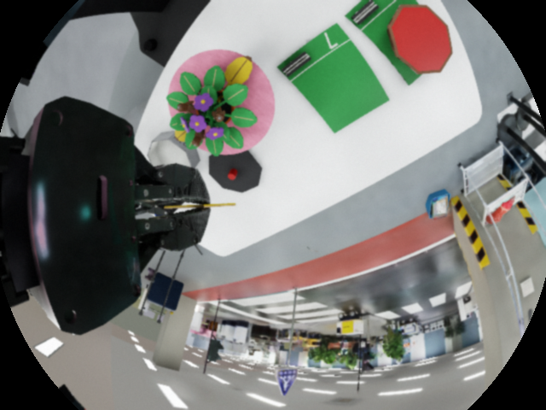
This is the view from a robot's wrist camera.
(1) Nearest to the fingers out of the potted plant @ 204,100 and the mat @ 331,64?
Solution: potted plant
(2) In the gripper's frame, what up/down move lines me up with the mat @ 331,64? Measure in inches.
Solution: 10.6 up
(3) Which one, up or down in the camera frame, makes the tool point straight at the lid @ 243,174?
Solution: up
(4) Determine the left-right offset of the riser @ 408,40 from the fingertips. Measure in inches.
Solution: 11.9 right
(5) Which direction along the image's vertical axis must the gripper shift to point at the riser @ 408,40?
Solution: up
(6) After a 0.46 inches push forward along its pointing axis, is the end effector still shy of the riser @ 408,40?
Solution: yep
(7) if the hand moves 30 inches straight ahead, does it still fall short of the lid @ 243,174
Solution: nope
